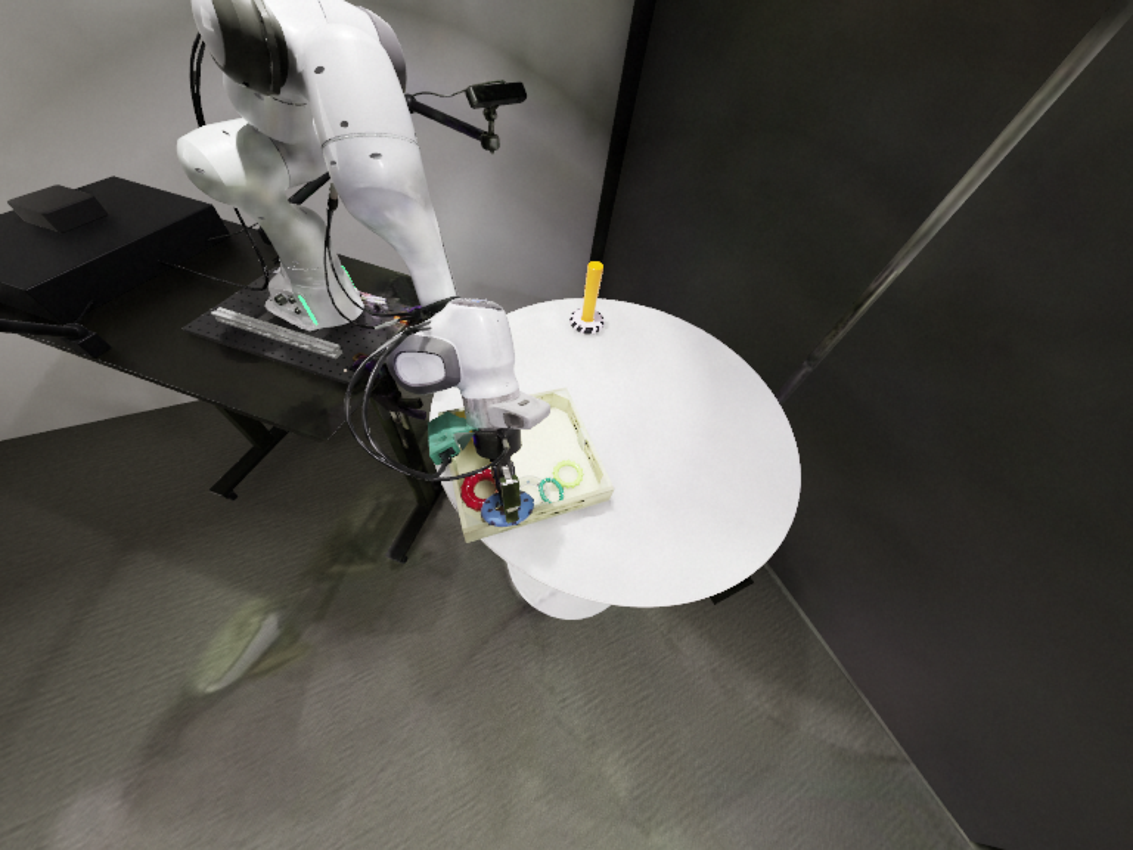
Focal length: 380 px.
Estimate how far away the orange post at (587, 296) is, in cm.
101.1
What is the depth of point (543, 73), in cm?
158.2
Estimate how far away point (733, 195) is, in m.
1.470
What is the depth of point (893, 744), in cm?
147.7
